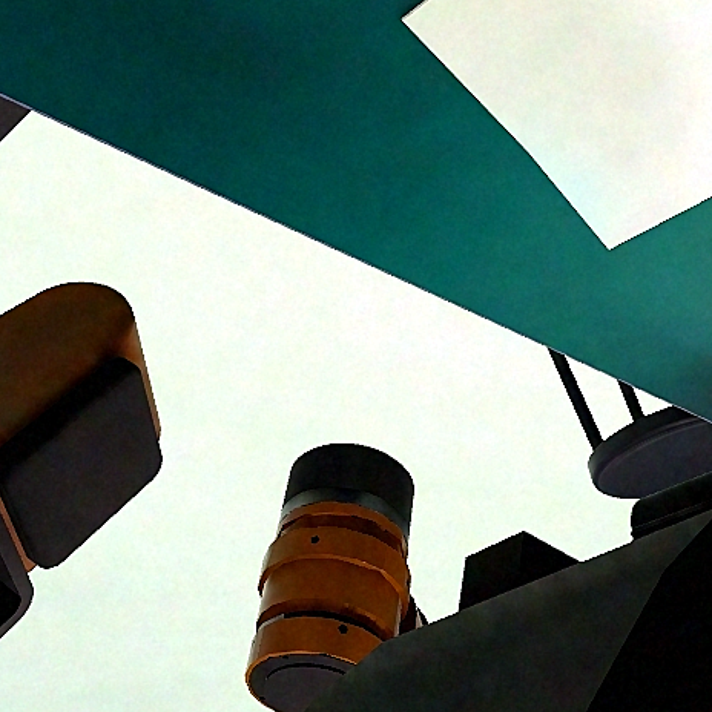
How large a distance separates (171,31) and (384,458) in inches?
14.42

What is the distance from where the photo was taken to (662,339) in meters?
0.54

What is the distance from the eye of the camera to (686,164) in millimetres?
410

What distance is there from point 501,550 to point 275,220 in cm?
34.5

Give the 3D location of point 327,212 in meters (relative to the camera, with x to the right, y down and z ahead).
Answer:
(-0.011, -0.054, 0.400)

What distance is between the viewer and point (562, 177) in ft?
1.32

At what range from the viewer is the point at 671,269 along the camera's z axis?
1.586ft

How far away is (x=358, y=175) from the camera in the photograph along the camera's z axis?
0.38 m

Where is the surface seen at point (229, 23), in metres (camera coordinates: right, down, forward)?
(-0.037, -0.098, 0.311)

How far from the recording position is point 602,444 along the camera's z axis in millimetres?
1527

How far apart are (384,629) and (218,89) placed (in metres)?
0.34

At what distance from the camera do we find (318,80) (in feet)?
1.11

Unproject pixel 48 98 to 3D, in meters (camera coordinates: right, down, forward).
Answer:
(-0.094, -0.079, 0.325)

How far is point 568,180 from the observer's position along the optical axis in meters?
0.41

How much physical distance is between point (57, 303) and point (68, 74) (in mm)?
204

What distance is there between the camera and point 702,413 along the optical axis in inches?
25.17
